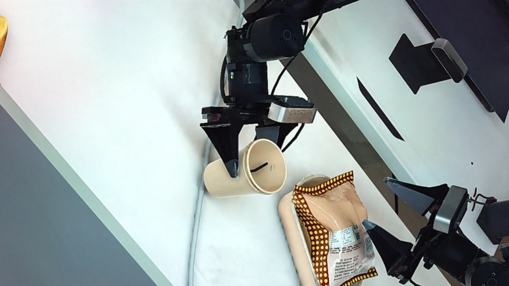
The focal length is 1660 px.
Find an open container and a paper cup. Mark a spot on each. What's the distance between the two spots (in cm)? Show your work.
Open container: at (302, 263), depth ≈ 244.5 cm
Paper cup: at (269, 179), depth ≈ 231.5 cm
Gap in the image plane ≈ 13.6 cm
Depth gap = 244.5 - 231.5 = 13.0 cm
Straight-line distance = √(gap in the image plane² + depth gap²) = √(13.6² + 13.0²) = 18.8 cm
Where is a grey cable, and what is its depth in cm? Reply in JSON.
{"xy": [197, 215], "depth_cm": 233.3}
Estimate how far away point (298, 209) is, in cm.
241.7
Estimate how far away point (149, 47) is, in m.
2.340
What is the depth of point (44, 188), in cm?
175.6
